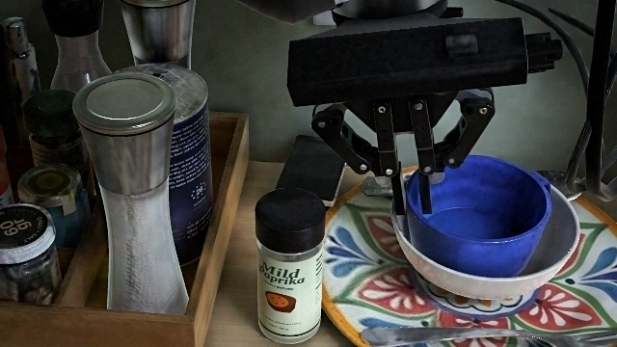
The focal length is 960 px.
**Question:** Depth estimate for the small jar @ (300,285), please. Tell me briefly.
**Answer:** Somewhere near 672 mm.

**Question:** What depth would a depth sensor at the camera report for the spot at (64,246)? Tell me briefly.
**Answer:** Looks like 730 mm.

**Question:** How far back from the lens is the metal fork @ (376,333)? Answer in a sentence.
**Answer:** That's 693 mm.

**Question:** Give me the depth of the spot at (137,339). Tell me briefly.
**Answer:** About 666 mm from the camera.

